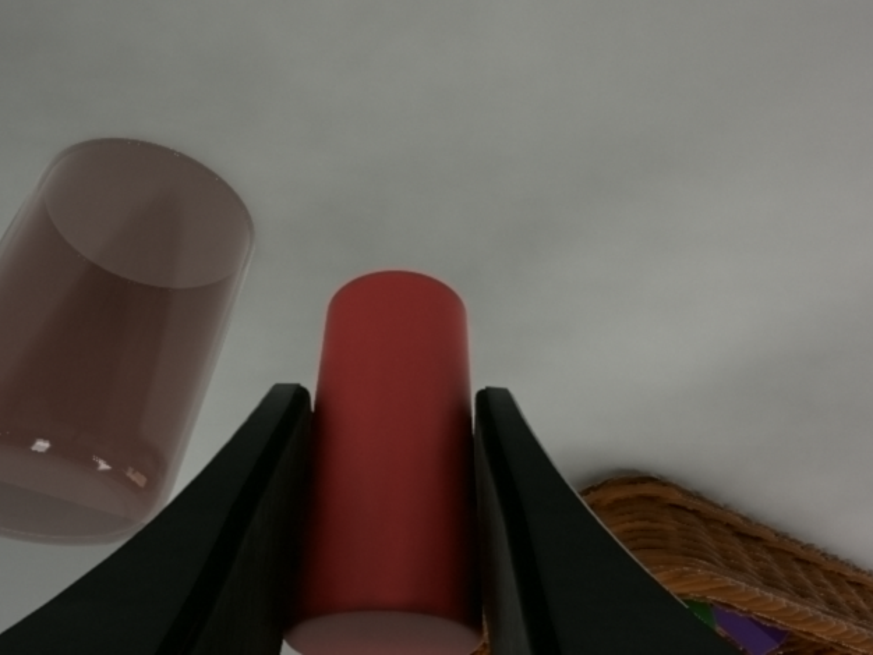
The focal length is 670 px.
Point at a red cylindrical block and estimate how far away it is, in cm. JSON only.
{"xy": [349, 587], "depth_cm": 8.4}
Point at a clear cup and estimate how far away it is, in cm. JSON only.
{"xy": [23, 439], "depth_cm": 13.2}
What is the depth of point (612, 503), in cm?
32.1
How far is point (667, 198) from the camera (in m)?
0.20
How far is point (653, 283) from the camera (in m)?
0.23
